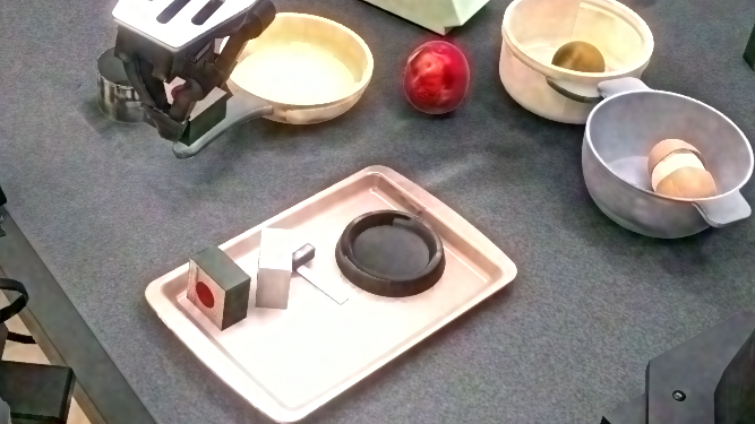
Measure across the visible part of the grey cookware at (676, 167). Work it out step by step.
Physical size ≈ 11.5 cm
Edges: (582, 139), (744, 187)
Apparent size = √((744 − 582)² + (187 − 139)²) = 169 px
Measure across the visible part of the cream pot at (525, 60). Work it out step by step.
Physical size ≈ 10.8 cm
Edges: (502, 37), (641, 74)
Apparent size = √((641 − 502)² + (74 − 37)²) = 144 px
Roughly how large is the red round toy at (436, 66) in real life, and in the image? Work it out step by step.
Physical size ≈ 5.5 cm
Edges: (436, 40), (436, 113)
Apparent size = 113 − 40 = 73 px
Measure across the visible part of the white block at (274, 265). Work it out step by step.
Physical size ≈ 5.1 cm
Edges: (271, 308), (278, 228)
Apparent size = √((278 − 271)² + (308 − 228)²) = 80 px
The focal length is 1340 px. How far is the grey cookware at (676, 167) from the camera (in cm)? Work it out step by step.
Depth = focal length × physical size / apparent size = 1340 × 11.5 / 169 = 91.2 cm
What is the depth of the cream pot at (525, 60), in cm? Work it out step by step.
Depth = focal length × physical size / apparent size = 1340 × 10.8 / 144 = 100.5 cm
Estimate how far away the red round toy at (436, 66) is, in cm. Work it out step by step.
Depth = focal length × physical size / apparent size = 1340 × 5.5 / 73 = 101.0 cm
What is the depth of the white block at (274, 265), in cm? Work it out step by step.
Depth = focal length × physical size / apparent size = 1340 × 5.1 / 80 = 85.4 cm
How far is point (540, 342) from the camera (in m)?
0.87
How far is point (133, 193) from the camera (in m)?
0.93
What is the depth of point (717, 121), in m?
0.98
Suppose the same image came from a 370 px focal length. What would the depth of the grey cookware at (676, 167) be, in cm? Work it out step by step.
Depth = focal length × physical size / apparent size = 370 × 11.5 / 169 = 25.2 cm
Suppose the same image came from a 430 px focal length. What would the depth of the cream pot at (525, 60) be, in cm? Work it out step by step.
Depth = focal length × physical size / apparent size = 430 × 10.8 / 144 = 32.2 cm
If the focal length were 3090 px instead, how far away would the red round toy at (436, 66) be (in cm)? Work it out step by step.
Depth = focal length × physical size / apparent size = 3090 × 5.5 / 73 = 232.8 cm
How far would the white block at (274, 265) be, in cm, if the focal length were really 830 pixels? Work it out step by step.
Depth = focal length × physical size / apparent size = 830 × 5.1 / 80 = 52.9 cm
